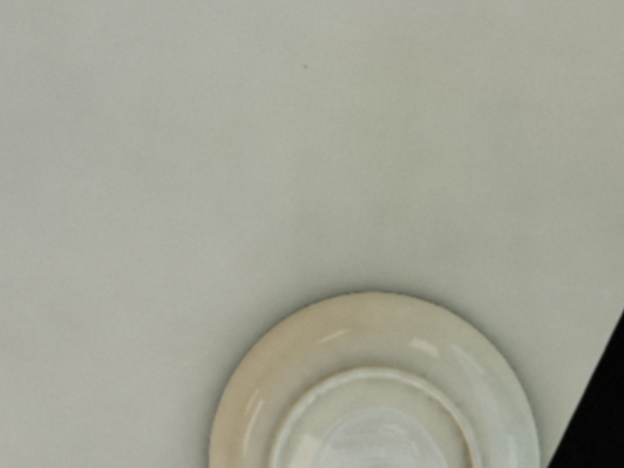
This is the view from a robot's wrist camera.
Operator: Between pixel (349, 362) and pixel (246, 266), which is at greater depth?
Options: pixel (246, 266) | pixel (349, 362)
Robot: pixel (246, 266)
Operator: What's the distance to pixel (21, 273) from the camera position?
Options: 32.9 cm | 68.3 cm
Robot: 32.9 cm
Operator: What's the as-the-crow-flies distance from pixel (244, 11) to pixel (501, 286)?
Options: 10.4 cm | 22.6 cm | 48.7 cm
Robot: 22.6 cm
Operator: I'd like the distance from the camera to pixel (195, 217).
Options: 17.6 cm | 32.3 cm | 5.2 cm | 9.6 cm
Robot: 32.3 cm
